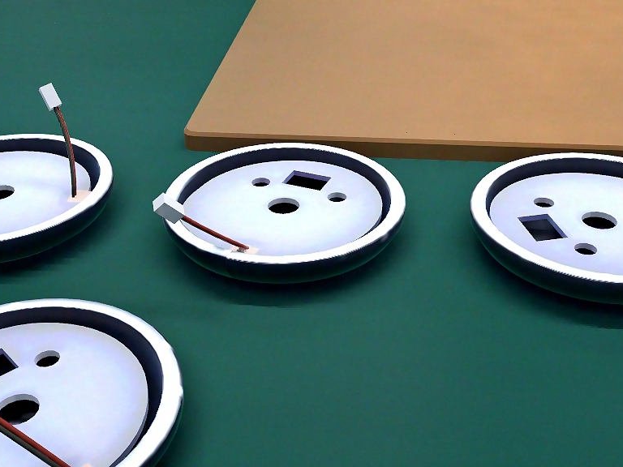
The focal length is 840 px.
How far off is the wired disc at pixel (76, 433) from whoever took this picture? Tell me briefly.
16 cm.
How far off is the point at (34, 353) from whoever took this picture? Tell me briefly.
18 cm.
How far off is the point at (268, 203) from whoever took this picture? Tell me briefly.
23 cm.
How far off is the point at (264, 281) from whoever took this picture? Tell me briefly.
21 cm.
